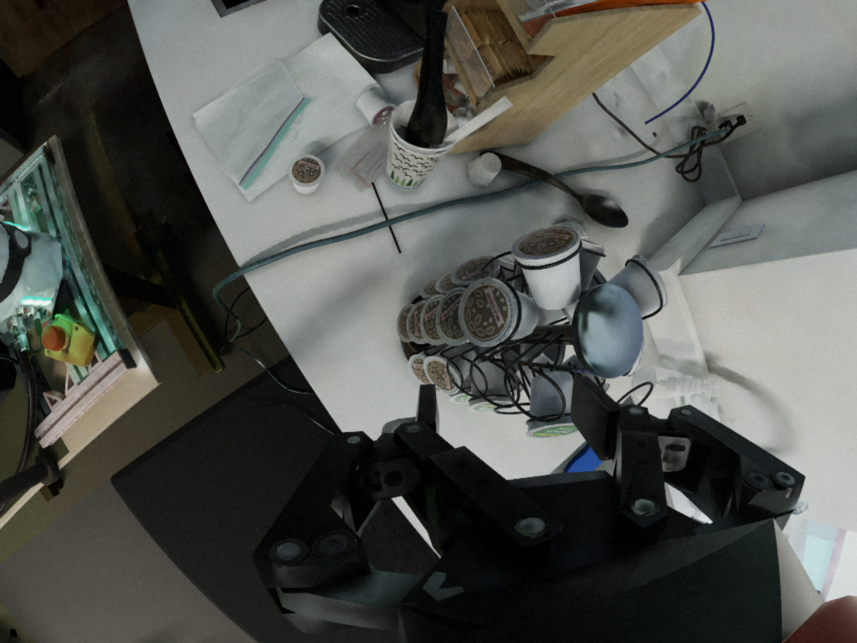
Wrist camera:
Ignoring sideways offset, the patterned paper cup at [404, 165] is ahead of the fingertips along the tool axis by 34.5 cm.
In the plane perpendicular to the gripper's axis, the tool must move to align with the patterned paper cup at [404, 165] by 6.5 cm left and 16.9 cm up.
Distance from the fingertips to point [587, 72]: 44.1 cm.
